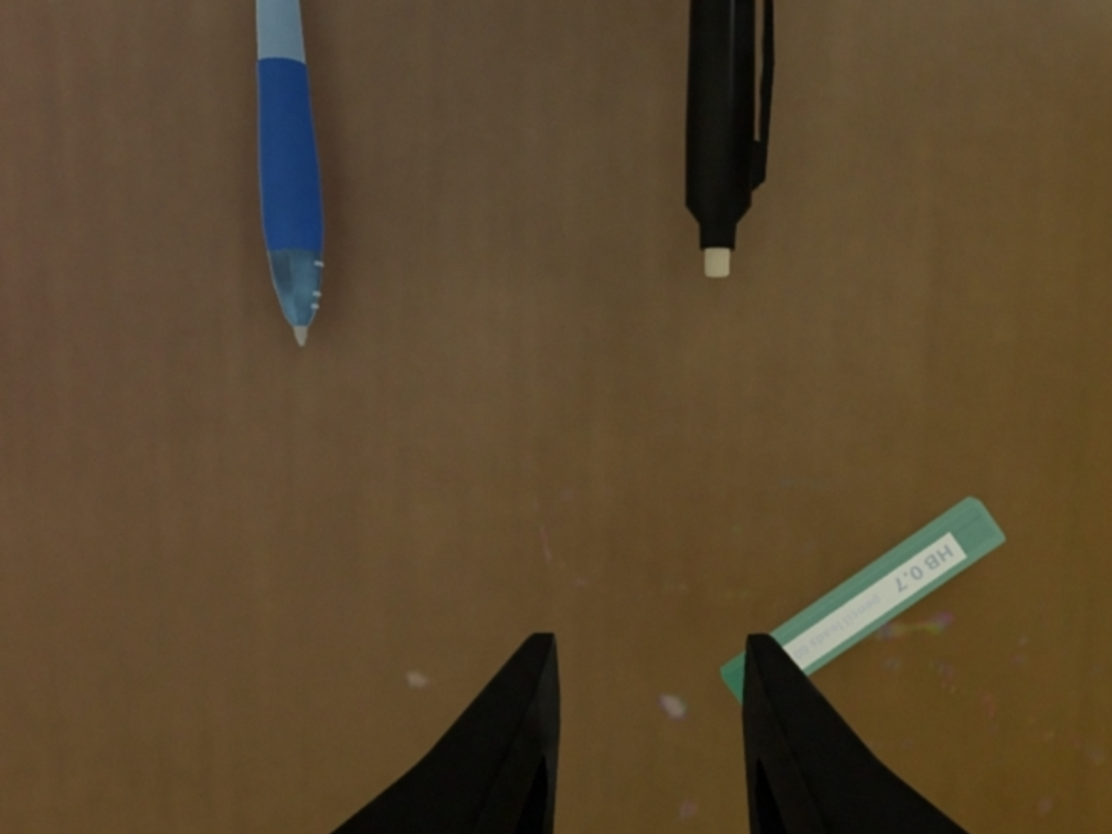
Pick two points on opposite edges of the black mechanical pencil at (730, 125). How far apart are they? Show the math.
True size ≈ 1.3 cm
Edge pixels: (685, 124), (768, 126)
Apparent size = √((768 - 685)² + (126 - 124)²) = 83 px
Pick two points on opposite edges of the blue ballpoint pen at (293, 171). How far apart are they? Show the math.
True size ≈ 1.1 cm
Edge pixels: (259, 174), (318, 170)
Apparent size = √((318 - 259)² + (174 - 170)²) = 59 px
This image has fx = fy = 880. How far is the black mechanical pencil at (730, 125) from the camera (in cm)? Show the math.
Depth = focal length · true size / apparent size = 880 · 1.3 / 83 = 13.8 cm
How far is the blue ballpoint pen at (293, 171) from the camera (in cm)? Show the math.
Depth = focal length · true size / apparent size = 880 · 1.1 / 59 = 16.4 cm
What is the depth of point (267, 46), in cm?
17.1
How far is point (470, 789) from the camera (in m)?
0.072
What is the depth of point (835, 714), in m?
0.086
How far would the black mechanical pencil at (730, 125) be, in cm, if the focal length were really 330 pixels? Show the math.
Depth = focal length · true size / apparent size = 330 · 1.3 / 83 = 5.2 cm
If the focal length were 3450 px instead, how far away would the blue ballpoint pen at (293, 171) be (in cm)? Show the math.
Depth = focal length · true size / apparent size = 3450 · 1.1 / 59 = 64.3 cm
